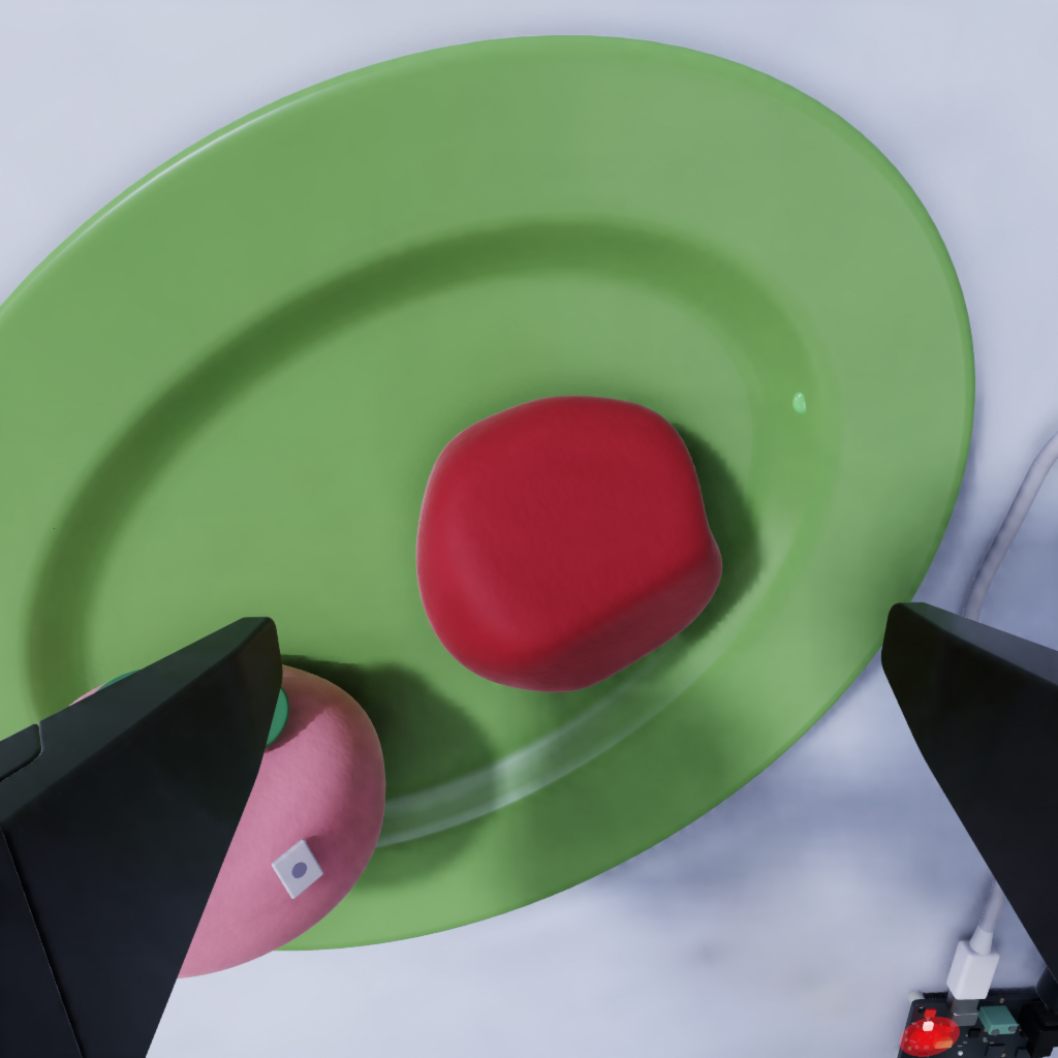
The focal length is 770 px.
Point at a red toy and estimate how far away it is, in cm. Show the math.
Position in the image: (556, 546)
Edge pixels: (418, 586), (702, 501)
Size in pixels = sqrt((702 - 418)**2 + (586 - 501)**2) = 296 px
True size ~ 4.9 cm
Distance = focal length * true size / size in pixels = 770 * 4.9 / 296 = 12.7 cm
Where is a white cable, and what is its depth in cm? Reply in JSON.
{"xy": [971, 987], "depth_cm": 22.2}
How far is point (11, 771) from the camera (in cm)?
6.6
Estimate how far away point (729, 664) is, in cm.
16.5
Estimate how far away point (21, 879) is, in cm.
6.0
